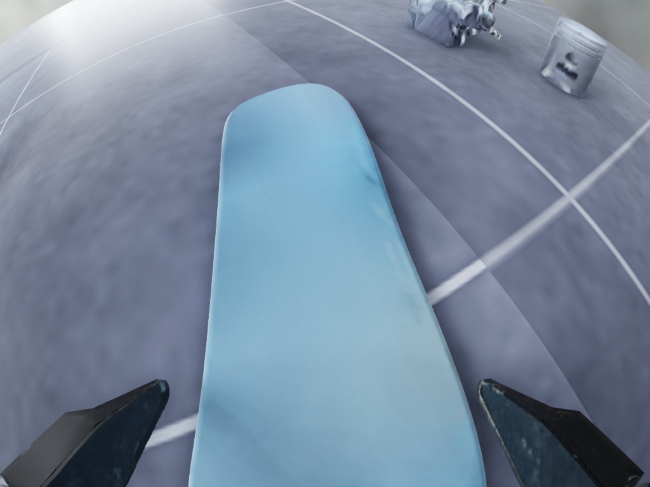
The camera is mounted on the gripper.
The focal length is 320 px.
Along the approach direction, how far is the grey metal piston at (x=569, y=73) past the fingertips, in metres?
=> 0.144 m
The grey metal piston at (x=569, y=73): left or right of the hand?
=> right
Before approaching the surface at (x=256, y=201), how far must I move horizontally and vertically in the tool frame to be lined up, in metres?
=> left: 0.028 m, up: 0.056 m
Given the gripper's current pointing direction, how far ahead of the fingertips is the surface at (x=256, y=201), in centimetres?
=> 3.9 cm
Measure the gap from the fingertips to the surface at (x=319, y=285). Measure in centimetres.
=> 3.1 cm
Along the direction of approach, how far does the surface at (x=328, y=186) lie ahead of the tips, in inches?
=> 1.7 in
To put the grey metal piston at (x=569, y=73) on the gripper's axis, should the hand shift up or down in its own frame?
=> up
